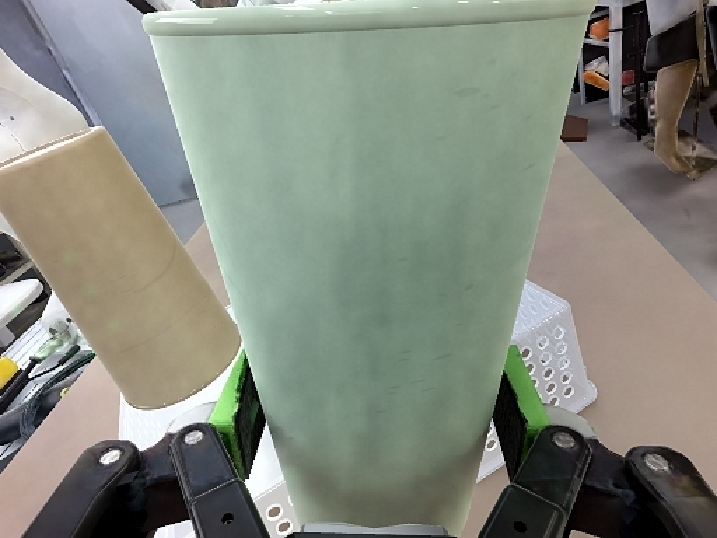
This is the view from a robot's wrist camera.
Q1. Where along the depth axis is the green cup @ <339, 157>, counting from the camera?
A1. The camera is 6.9 centimetres from the green cup @ <339, 157>.

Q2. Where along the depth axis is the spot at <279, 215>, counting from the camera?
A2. The camera is 7.8 centimetres from the spot at <279, 215>.

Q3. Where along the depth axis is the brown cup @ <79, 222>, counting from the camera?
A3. The camera is 23.6 centimetres from the brown cup @ <79, 222>.

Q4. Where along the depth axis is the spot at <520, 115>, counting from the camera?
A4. The camera is 7.3 centimetres from the spot at <520, 115>.

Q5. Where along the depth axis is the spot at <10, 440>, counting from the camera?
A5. The camera is 68.8 centimetres from the spot at <10, 440>.

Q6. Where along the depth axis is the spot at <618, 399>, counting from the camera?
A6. The camera is 28.7 centimetres from the spot at <618, 399>.

